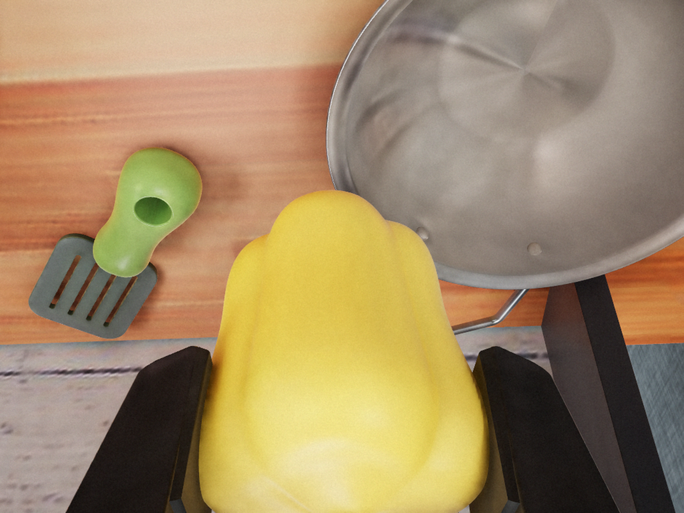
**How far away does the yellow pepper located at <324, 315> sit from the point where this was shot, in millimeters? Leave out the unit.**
98

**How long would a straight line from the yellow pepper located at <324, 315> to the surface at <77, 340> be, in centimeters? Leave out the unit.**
18.2

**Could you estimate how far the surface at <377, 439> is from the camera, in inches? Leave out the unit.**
3.6

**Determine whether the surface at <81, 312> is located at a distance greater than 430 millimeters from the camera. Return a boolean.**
False

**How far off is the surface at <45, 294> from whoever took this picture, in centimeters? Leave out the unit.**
22.0

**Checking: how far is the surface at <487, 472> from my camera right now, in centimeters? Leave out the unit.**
10.1

